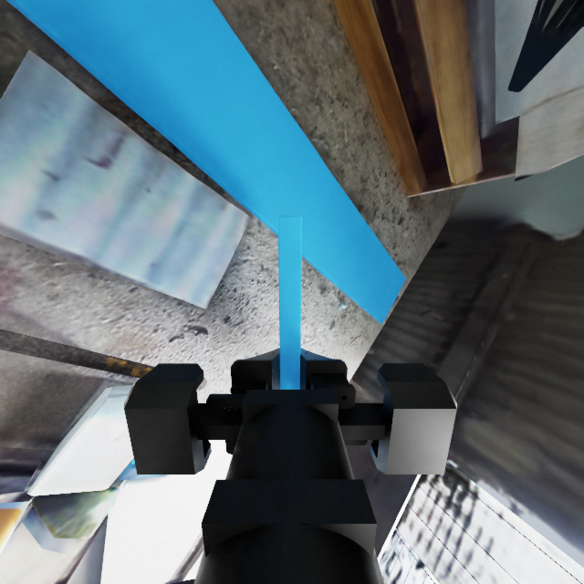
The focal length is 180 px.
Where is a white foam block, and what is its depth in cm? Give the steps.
Position in the image: (105, 433)
Endpoints: (70, 431), (120, 472)
Size in the image = √((120 - 70)² + (472 - 431)²) = 65 px
Real size ≈ 9.1 cm
Depth = focal length × real size / size in the image = 180 × 9.1 / 65 = 25.2 cm
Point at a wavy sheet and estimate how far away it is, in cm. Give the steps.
Position in the image: (73, 160)
Endpoints: (59, 255), (146, 141)
Size in the image = √((146 - 59)² + (255 - 141)²) = 143 px
Real size ≈ 18.3 cm
Depth = focal length × real size / size in the image = 180 × 18.3 / 143 = 23.0 cm
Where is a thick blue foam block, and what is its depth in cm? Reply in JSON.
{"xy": [293, 237], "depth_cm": 13.0}
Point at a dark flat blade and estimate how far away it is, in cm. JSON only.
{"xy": [122, 365], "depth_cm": 28.0}
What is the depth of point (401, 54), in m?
0.394
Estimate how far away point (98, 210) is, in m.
0.231
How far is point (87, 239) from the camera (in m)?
0.231
